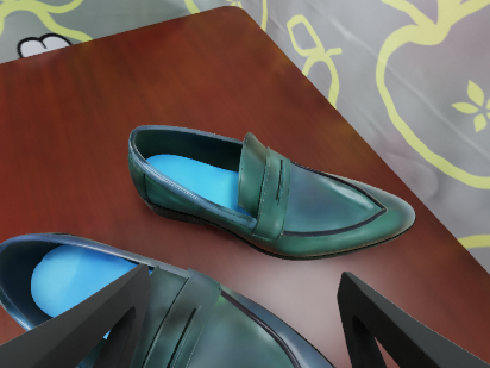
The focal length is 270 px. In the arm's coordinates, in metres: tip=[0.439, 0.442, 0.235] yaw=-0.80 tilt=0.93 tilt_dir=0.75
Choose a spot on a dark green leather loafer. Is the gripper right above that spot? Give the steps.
Dark green leather loafer: pixel (363, 213)
Going straight down, the gripper lands at: (236, 305)
Gap right in the picture ~ 0.127 m
Gap up in the picture ~ 0.091 m
Picture right, in the arm's axes = (cos(yaw), sin(yaw)) = (cos(-0.80), sin(-0.80)) = (0.697, -0.717)
Picture up, in the arm's axes = (-sin(yaw), cos(yaw)) = (0.717, 0.697)
Move = gap right * picture right + gap up * picture up = 0.127 * (0.697, -0.717) + 0.091 * (0.717, 0.697) = (0.154, -0.028) m
Goal = tip + move = (0.439, 0.442) + (0.154, -0.028) = (0.593, 0.414) m
Distance to move = sqrt(0.154**2 + (-0.028)**2) = 0.157 m
Lined up (within 0.02 m)? 0.157 >= 0.02, so no
